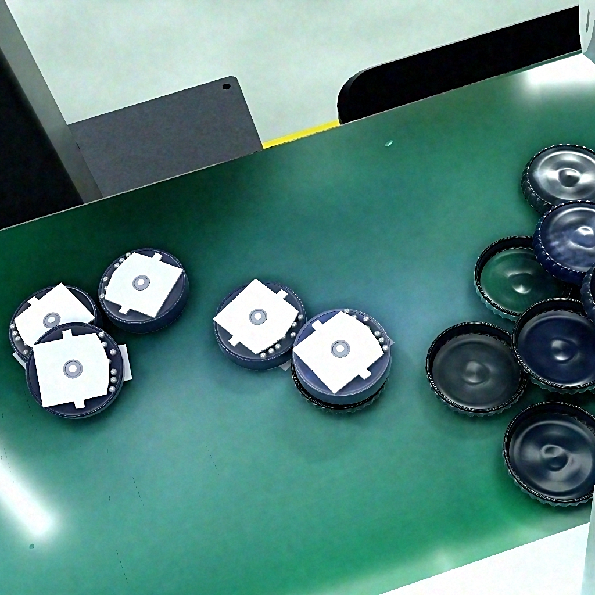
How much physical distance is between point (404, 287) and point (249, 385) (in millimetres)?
109

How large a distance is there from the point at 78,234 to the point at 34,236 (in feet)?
0.097

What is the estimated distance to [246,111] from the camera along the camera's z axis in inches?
46.95

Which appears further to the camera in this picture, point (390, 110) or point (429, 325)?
point (390, 110)

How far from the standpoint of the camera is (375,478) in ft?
1.454

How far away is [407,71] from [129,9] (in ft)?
3.236

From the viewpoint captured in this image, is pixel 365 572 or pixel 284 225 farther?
pixel 284 225

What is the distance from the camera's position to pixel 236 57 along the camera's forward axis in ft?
5.461

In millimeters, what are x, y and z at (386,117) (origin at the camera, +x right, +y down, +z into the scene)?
(60, -122, 569)

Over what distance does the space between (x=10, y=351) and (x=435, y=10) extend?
1.386 meters

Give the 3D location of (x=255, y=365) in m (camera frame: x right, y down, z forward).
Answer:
(-0.023, 0.038, 0.475)

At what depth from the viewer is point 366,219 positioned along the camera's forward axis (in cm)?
52.8

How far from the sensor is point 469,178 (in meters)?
0.536

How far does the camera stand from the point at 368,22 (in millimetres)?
1674

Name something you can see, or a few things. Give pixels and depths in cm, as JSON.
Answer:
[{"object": "round black cover", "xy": [461, 383], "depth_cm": 46.4}]

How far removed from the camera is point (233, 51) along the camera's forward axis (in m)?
1.673

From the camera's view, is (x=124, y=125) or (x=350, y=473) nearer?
(x=350, y=473)

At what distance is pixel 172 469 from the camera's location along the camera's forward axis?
458 millimetres
